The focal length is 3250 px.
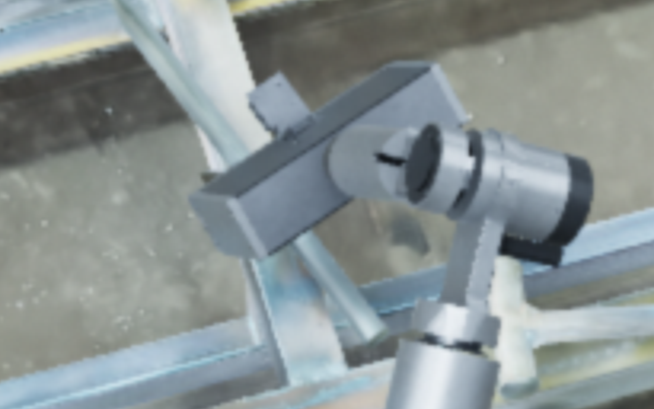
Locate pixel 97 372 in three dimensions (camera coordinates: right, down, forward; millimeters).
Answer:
(-160, 117, 2264)

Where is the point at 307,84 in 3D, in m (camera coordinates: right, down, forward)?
(-0.016, -0.099, 2.703)

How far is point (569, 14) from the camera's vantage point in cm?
274.0

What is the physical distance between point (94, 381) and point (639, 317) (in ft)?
1.27

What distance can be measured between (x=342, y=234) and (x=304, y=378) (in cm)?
49.5

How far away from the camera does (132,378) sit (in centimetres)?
226.4

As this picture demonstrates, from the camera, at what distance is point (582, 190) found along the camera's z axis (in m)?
1.85

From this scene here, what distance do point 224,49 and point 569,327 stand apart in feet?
1.06

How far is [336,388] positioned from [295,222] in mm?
219

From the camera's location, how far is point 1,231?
263.3 cm

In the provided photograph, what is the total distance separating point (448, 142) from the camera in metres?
1.83

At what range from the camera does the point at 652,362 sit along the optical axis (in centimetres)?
217.4

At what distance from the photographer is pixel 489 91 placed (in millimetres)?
2704

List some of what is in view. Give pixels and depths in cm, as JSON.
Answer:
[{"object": "grey hammer", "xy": [521, 375], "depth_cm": 212.9}]

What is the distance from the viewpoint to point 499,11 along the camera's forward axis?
274.0cm
